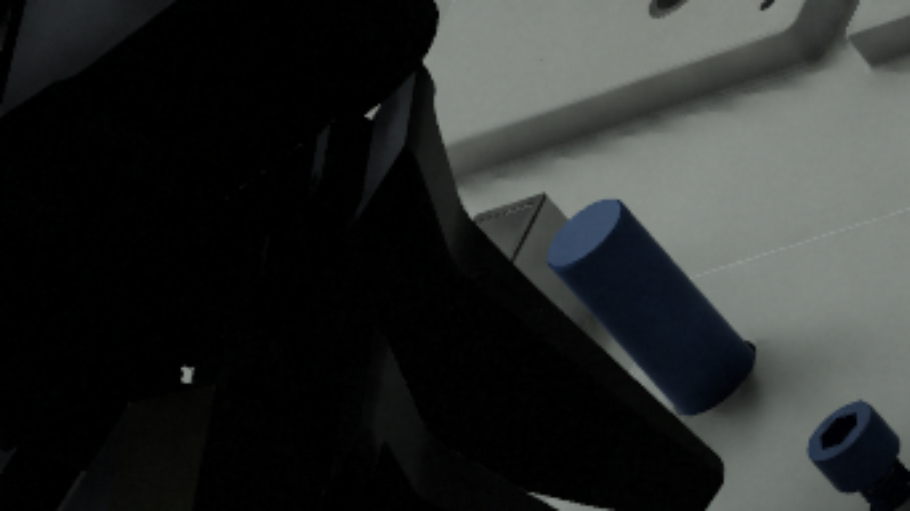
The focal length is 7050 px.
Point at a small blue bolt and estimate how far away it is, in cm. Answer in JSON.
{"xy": [850, 432], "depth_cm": 110.7}
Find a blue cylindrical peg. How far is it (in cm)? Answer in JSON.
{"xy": [650, 278], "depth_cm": 115.4}
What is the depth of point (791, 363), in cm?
116.0
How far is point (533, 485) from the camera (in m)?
1.092
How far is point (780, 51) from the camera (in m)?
1.263
